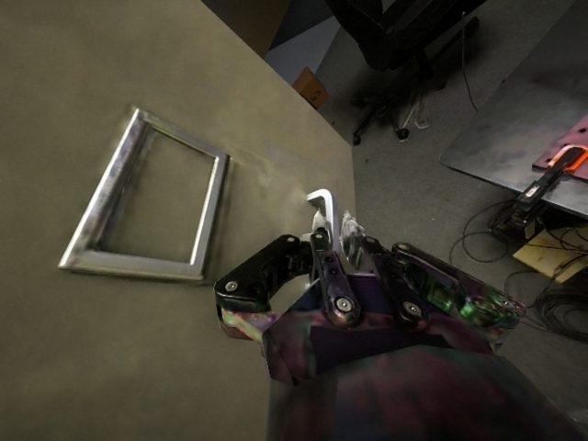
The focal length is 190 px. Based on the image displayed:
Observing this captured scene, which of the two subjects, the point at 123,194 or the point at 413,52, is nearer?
the point at 123,194

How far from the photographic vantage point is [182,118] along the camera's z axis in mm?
125

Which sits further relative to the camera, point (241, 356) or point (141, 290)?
point (241, 356)

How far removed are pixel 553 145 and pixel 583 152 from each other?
3.6 centimetres

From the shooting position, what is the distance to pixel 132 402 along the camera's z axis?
8.1 cm

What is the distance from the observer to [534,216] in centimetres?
33.9

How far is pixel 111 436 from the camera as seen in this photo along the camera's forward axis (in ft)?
0.25

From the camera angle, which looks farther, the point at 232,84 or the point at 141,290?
the point at 232,84

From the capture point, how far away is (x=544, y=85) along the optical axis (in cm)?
33.6

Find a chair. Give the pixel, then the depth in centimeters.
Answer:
[393, 29], 88.4 centimeters

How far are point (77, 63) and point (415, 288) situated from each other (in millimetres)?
219

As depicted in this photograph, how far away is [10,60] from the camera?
79 mm

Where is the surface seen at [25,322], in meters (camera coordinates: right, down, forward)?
(-0.096, 0.036, 0.068)

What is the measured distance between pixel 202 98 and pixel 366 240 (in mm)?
153

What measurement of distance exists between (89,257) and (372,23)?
1347 mm

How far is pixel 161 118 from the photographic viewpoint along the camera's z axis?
0.380 ft

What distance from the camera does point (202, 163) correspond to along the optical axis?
0.13 m

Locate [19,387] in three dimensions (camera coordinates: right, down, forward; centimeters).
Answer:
(-9.3, 5.6, 6.4)
